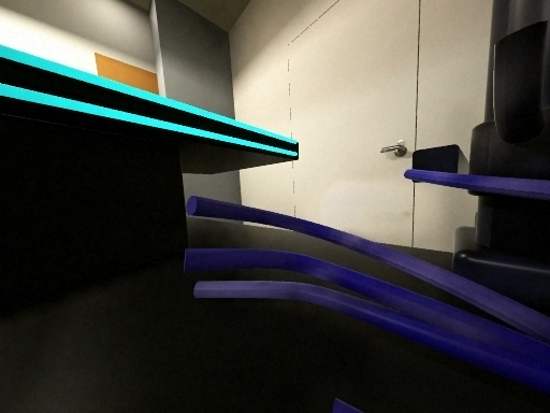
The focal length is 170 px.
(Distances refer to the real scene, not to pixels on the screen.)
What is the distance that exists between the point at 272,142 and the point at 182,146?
101 mm

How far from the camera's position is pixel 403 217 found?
3.350 ft

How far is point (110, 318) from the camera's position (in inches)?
2.82

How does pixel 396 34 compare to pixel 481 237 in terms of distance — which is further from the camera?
pixel 396 34

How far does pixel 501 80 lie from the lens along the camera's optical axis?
0.064 metres

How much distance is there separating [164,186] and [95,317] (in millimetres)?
91

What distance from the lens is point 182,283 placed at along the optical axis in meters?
0.097

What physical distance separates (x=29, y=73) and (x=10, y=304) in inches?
4.48

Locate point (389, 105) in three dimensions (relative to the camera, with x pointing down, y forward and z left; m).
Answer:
(-0.601, 1.009, -0.684)

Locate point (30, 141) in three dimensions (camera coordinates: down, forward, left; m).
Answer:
(-0.033, 0.086, 0.124)

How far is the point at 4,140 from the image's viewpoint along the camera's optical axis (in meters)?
0.080

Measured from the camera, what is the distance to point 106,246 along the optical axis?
110 millimetres

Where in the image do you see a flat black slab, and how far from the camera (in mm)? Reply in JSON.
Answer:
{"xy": [136, 115], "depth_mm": 111}

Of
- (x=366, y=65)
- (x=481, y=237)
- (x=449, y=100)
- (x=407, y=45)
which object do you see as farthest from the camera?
(x=366, y=65)

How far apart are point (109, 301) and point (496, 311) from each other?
153 mm

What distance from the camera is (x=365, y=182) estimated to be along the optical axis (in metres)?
1.151

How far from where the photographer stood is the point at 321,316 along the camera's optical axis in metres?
0.069
